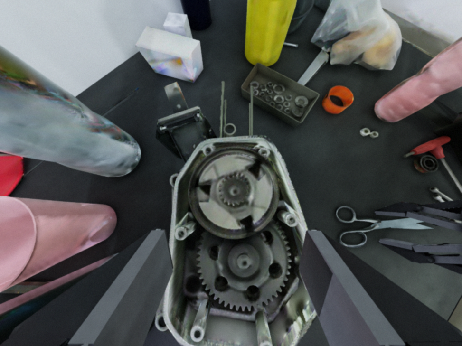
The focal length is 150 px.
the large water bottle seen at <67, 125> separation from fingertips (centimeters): 21.5
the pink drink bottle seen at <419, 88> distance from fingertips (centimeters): 38.4
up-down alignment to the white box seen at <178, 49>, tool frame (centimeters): up 18.3
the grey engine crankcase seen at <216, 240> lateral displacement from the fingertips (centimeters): left 1.9
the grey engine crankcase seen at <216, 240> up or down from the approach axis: down
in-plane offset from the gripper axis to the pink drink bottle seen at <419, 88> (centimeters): right 30.3, up 10.7
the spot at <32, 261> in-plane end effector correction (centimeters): left 20.1, down 7.1
